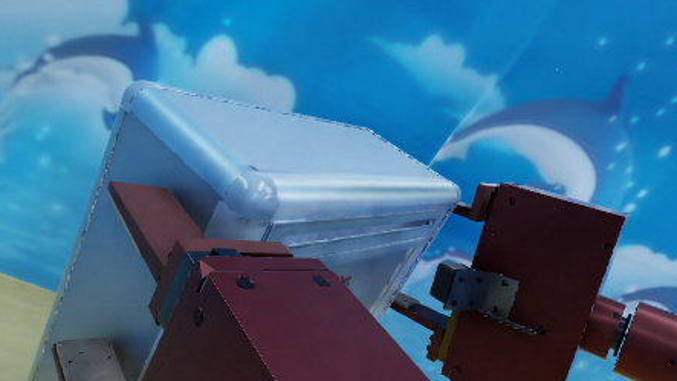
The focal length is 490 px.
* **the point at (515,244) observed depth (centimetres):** 32.0
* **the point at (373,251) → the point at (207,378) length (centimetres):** 17.9
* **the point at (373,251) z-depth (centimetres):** 28.0
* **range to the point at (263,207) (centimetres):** 17.7
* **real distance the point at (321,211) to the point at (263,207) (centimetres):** 3.8
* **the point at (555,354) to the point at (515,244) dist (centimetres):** 7.1
